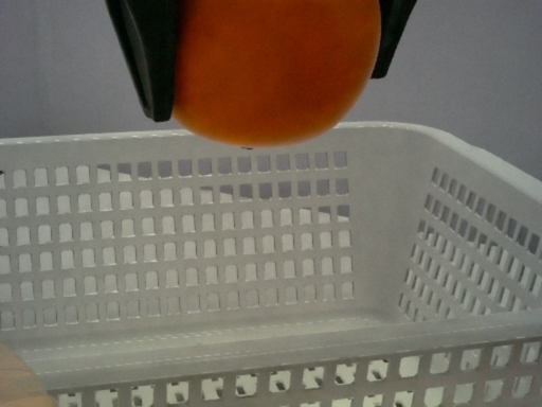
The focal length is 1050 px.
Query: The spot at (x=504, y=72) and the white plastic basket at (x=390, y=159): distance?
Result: 21.9 centimeters
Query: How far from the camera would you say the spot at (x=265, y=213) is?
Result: 76.1 centimeters
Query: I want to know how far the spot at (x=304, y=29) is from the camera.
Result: 30.1 centimeters
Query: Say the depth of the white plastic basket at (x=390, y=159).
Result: 56.1 centimeters
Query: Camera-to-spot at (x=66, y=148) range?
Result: 52.8 centimeters
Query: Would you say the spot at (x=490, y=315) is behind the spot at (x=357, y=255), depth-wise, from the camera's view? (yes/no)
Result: No
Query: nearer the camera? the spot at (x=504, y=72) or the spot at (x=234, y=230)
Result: The spot at (x=234, y=230)
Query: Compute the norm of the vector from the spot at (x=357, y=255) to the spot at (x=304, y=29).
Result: 27.7 centimeters
